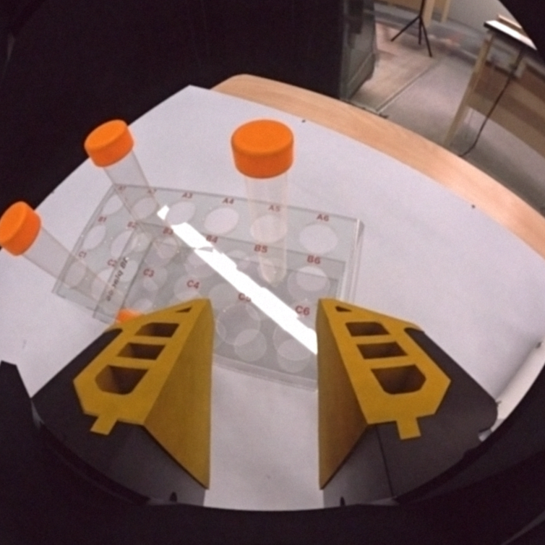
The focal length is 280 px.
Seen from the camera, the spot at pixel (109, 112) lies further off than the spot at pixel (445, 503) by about 0.81 m.
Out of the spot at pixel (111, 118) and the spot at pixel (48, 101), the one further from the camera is the spot at pixel (111, 118).
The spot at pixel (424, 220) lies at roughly 0.22 m from the camera.
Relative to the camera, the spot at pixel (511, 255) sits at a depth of 0.20 m.
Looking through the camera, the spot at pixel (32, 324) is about 0.19 m away.
